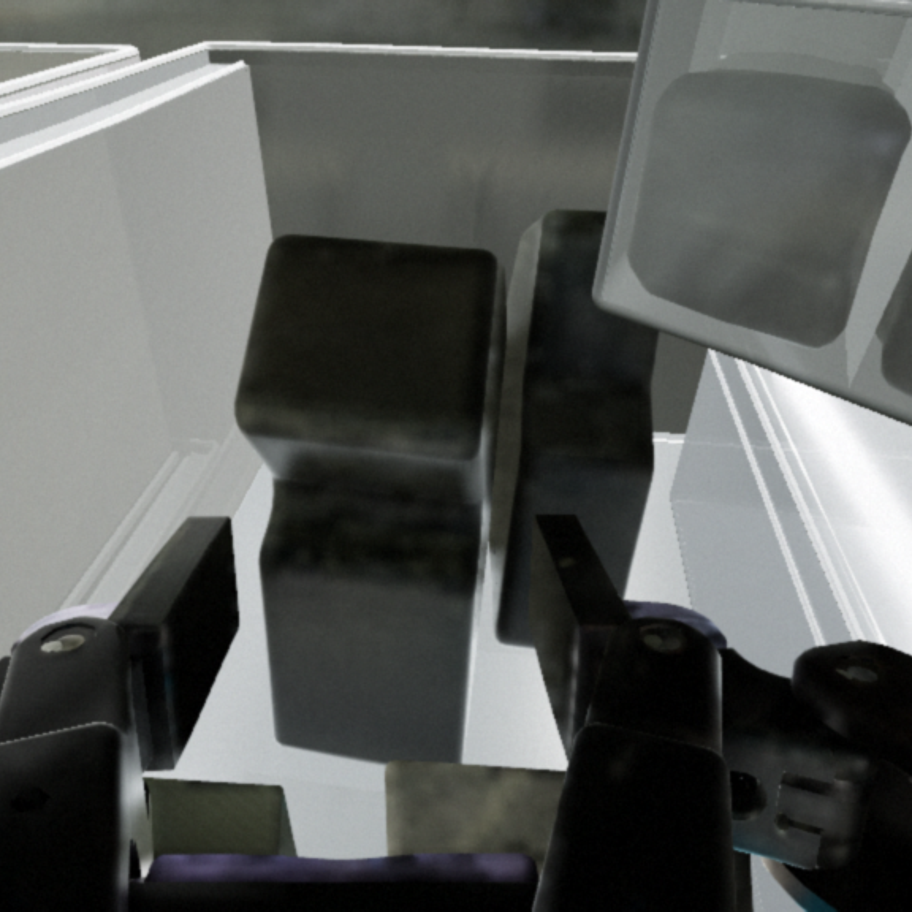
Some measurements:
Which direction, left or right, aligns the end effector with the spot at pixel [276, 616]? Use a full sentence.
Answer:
Compared with the jaws, the spot at pixel [276, 616] is off to the left.
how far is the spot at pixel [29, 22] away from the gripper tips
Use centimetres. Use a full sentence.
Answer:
The straight-line distance between the gripper tips and the spot at pixel [29, 22] is 23.8 centimetres.
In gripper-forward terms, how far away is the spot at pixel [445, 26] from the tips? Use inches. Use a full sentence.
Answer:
Projected onto the approach axis, the distance from the fingertips to the spot at pixel [445, 26] comes to 5.3 inches.
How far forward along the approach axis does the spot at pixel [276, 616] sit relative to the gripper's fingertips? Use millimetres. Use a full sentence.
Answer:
The spot at pixel [276, 616] lies ahead of the gripper tips, along the gripper axis, by 5 millimetres.
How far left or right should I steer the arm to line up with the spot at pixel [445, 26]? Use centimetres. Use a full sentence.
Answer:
Relative to the jaws, the side-to-side position of the spot at pixel [445, 26] is 1.6 centimetres right.
